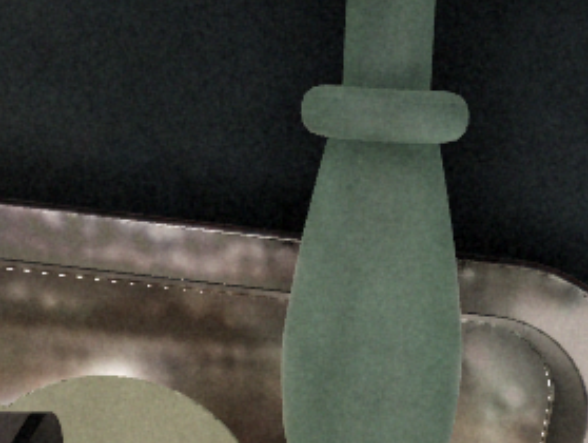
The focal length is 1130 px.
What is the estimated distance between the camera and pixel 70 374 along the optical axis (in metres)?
0.221

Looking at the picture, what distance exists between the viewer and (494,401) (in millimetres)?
216

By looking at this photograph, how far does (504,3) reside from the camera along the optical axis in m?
0.199

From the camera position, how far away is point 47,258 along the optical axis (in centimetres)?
20.3

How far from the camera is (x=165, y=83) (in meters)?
0.207

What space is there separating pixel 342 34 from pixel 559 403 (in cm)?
8.1

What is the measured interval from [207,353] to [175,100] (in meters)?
0.048

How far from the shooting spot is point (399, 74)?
0.567 feet

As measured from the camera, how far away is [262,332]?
0.216 metres

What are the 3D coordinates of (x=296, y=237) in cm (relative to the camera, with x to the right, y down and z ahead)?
(0.0, 0.3, 20.1)

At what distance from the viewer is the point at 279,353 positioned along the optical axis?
0.217 meters

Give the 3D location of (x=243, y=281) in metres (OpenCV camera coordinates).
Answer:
(-0.009, 0.011, 0.203)

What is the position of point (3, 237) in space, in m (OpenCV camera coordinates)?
(-0.051, 0.003, 0.203)

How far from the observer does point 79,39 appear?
0.206 meters
